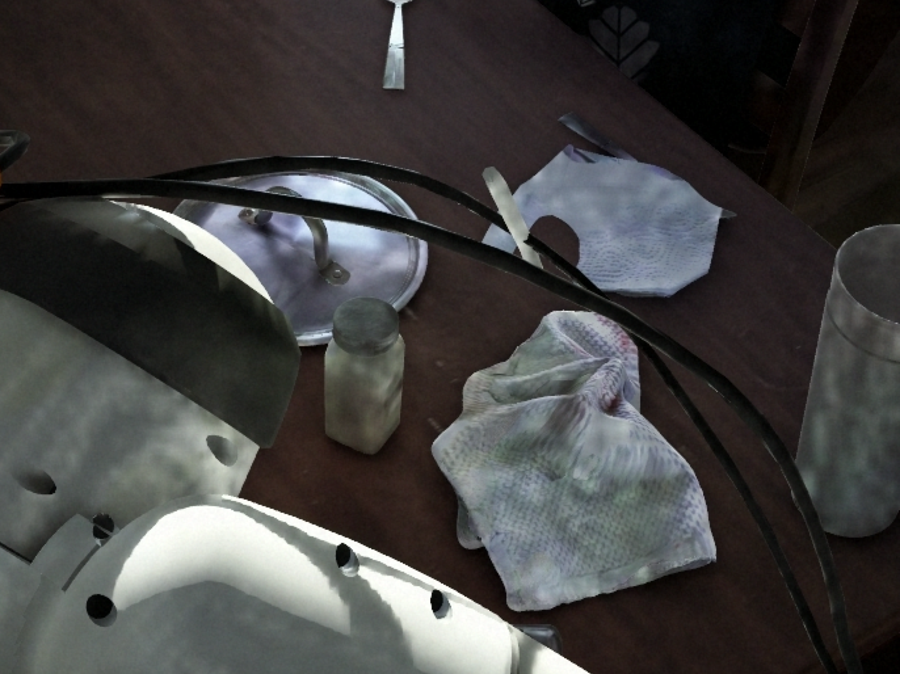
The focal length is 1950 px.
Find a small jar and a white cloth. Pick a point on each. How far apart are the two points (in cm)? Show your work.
Small jar: pixel (362, 416), depth ≈ 125.2 cm
White cloth: pixel (626, 515), depth ≈ 122.7 cm
Offset in the image plane ≈ 17.8 cm
Depth offset = 125.2 - 122.7 = 2.5 cm
Total distance = sqrt(offset in the image plane^2 + depth offset^2) = sqrt(17.8^2 + 2.5^2) = 18.0 cm
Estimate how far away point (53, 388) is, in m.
0.555
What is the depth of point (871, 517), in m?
1.227
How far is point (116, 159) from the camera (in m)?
1.484
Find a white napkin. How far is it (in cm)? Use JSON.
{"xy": [675, 226], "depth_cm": 143.3}
